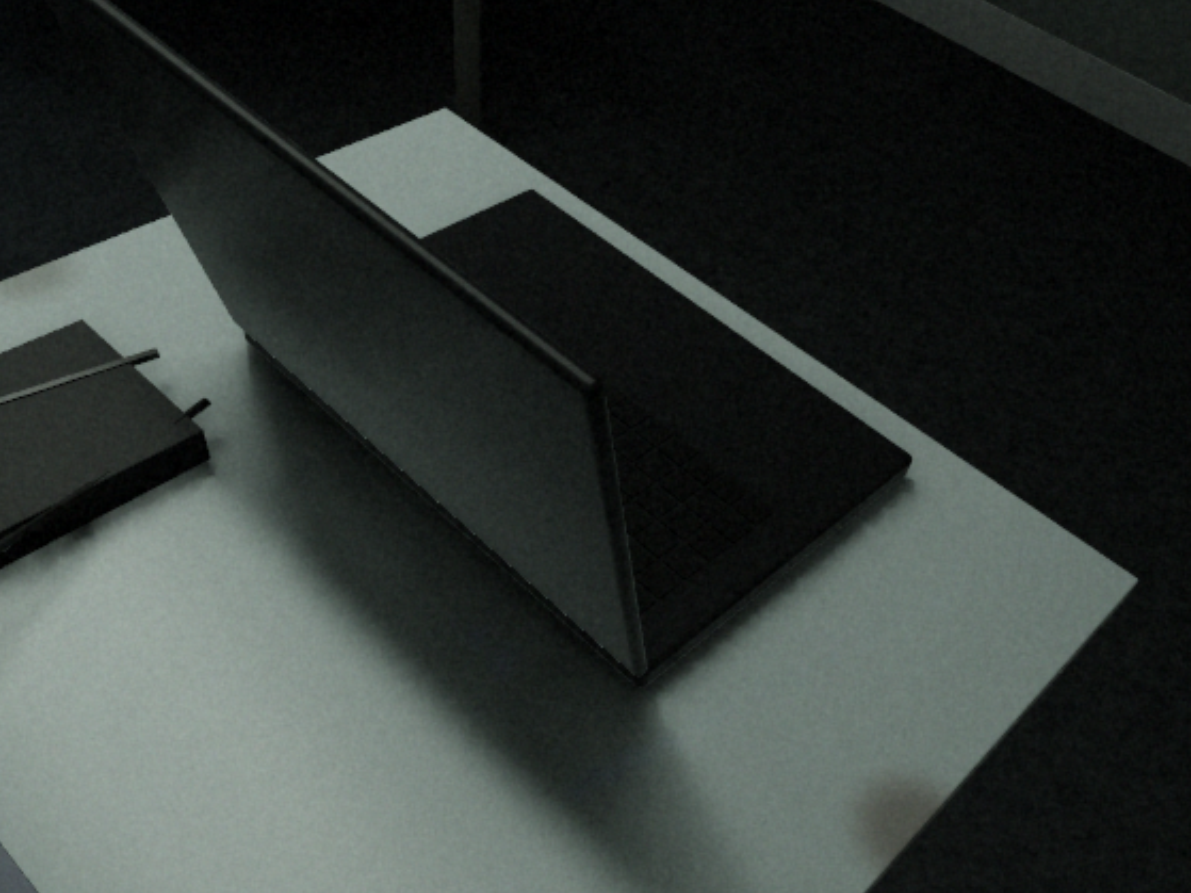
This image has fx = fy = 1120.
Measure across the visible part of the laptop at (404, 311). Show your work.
Real size ≈ 38.8 cm
Edge pixels: (104, 99), (781, 576)
Size in pixels = √((781 − 104)² + (576 − 99)²) = 828 px
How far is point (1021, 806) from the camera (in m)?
1.38
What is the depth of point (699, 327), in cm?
69.8
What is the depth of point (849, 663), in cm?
57.9
